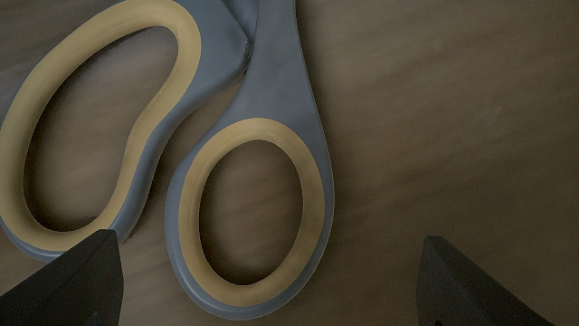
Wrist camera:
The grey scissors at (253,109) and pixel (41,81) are 52 mm apart.
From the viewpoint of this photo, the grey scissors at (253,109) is 161 mm away.
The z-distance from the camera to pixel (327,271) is 169 mm.
